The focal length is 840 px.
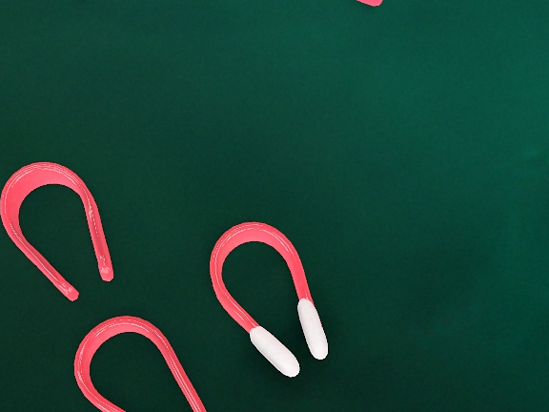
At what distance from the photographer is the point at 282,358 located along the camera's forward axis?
0.652 ft

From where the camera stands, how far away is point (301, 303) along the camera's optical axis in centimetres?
20.7

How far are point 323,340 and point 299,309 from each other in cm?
1.1

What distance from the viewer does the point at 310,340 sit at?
0.659 ft

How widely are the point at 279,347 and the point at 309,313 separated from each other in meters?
0.011

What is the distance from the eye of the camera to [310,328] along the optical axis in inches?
7.95

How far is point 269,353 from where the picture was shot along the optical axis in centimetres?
20.1

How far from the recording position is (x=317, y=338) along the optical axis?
0.200 meters

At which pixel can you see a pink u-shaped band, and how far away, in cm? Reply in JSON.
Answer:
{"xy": [255, 235], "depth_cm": 21.2}

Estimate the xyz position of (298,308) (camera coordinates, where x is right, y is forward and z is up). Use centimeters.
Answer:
(0.6, 20.7, -2.5)

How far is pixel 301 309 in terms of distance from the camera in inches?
8.11

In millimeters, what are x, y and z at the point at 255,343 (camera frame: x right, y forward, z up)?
(-5, 204, -33)

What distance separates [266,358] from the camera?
20.5 centimetres
